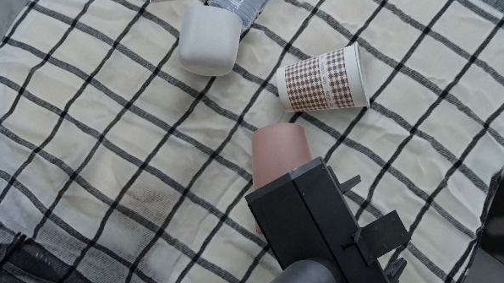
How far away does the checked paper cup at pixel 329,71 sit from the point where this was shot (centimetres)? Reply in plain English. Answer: It's 86.6 cm away.
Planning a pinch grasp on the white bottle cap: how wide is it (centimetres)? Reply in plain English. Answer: Just about 6.6 cm.
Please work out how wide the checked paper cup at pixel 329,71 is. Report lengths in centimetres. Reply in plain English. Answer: It's about 5.9 cm across.
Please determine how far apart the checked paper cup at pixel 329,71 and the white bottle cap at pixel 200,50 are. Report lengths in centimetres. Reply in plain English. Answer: I'd say 14.2 cm.
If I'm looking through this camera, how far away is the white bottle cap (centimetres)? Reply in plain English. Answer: Approximately 88.5 cm.
